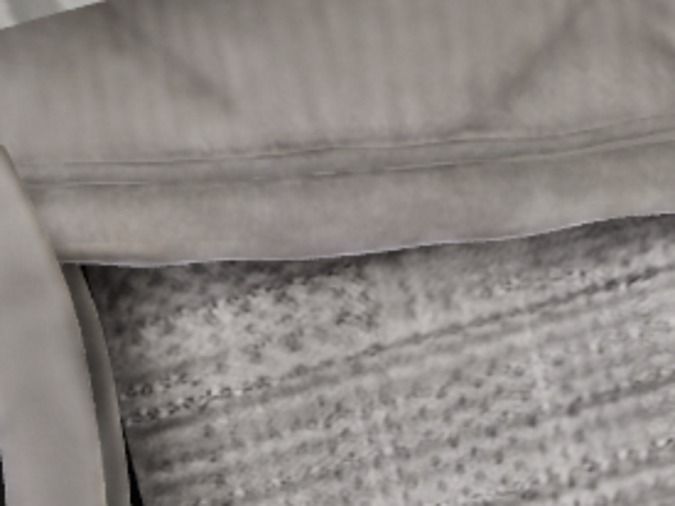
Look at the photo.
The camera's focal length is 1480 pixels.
Q: From the camera's point of view, is point (207,185) more than 0.3 m away? Write 1 for yes and 0 for no.
A: 0
Q: Kindly provide the distance between point (168,148) and point (207,185). In m, please. Leave out the unit.
A: 0.006
Q: Tell me the distance between the camera and point (393,67). In m, please. Leave out the unit.
A: 0.152
Q: How far does the camera sit from point (416,200)? In m, please. Leave out the unit.
A: 0.153
Q: Give the depth of point (438,116) relative to the camera. In m, please. Leave out the unit.
A: 0.154
